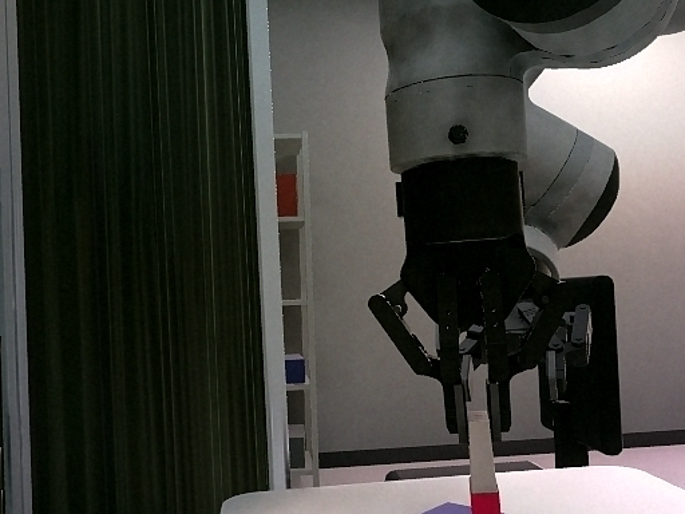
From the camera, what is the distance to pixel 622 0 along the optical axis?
34.6cm

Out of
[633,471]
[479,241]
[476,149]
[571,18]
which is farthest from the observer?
[633,471]

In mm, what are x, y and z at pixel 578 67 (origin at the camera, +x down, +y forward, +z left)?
(-116, 442, -145)

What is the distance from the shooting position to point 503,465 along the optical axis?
198.8 cm

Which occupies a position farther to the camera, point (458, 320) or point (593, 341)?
point (593, 341)

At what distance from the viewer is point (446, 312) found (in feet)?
1.472

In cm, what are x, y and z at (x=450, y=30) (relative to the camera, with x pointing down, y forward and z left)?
(-13.4, 42.5, -6.3)

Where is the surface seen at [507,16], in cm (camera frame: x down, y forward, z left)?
(-11.5, 34.5, -7.9)

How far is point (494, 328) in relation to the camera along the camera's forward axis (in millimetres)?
441

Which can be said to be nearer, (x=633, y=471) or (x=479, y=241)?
(x=479, y=241)

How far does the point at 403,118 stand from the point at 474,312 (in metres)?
0.128

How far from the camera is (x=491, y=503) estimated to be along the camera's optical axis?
0.436 m

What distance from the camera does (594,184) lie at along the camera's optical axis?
704 millimetres

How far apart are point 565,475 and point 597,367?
766 mm

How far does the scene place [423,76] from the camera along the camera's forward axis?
0.427 meters

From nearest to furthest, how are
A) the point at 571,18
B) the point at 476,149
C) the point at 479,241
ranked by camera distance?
the point at 571,18, the point at 476,149, the point at 479,241

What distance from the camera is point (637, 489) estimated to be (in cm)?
90.0

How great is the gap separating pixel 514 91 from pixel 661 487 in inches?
26.65

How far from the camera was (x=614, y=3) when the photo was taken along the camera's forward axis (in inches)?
13.33

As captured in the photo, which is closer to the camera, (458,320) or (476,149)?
(476,149)

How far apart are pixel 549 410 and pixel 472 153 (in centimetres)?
169.0

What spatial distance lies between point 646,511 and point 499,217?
55.1 cm

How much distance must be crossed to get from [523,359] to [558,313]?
0.035 metres
